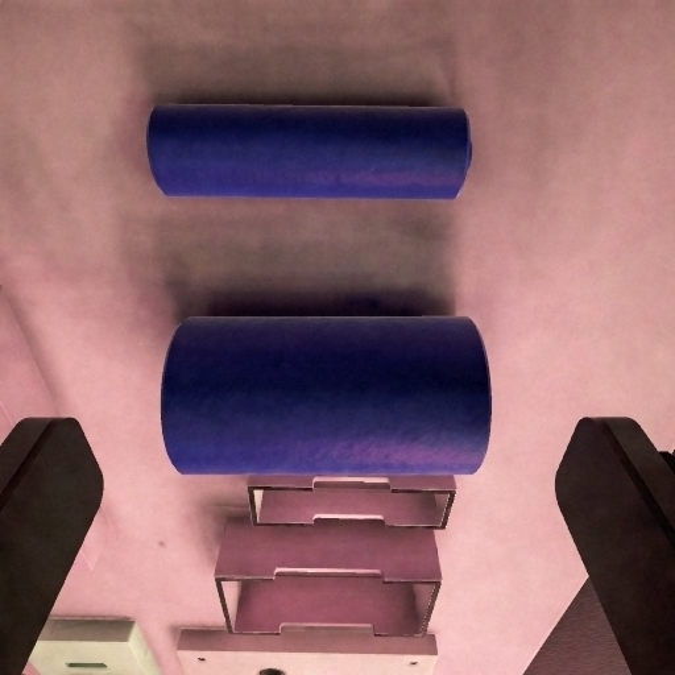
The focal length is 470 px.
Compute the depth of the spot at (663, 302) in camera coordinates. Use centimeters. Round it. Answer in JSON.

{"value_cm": 10}

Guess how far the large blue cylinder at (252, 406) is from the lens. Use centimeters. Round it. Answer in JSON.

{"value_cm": 8}

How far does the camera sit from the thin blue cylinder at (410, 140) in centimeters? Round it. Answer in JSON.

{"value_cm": 7}

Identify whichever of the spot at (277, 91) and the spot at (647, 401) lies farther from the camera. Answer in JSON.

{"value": "spot at (647, 401)"}

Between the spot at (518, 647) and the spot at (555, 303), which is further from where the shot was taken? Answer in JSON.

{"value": "spot at (518, 647)"}

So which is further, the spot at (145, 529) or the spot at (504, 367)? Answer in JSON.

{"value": "spot at (145, 529)"}

